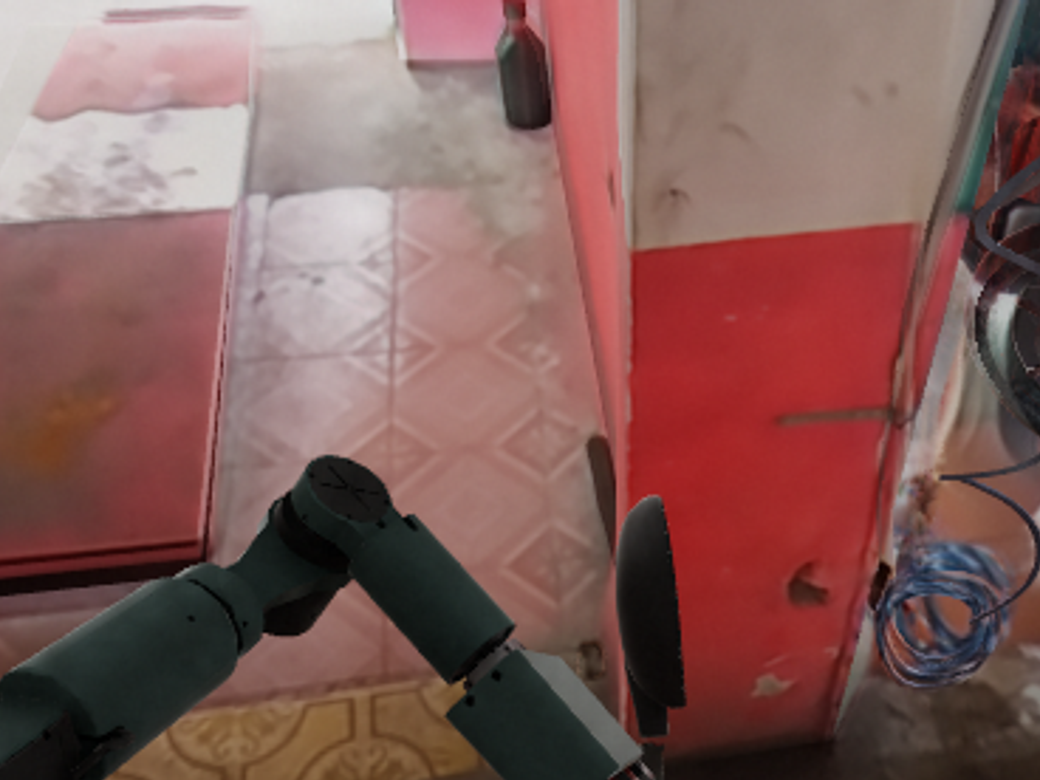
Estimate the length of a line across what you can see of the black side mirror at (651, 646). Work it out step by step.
Actual span ≈ 15.5 cm
Endpoints: (637, 503), (660, 737)
Apparent span = sqrt((660 - 637)^2 + (737 - 503)^2) = 235 px
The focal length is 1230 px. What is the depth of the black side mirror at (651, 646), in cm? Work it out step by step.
Depth = focal length * actual span / apparent span = 1230 * 15.5 / 235 = 81.1 cm
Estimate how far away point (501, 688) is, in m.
0.567
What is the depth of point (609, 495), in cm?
233.9
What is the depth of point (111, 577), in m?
2.182
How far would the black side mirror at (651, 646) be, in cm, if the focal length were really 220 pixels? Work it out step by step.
Depth = focal length * actual span / apparent span = 220 * 15.5 / 235 = 14.5 cm
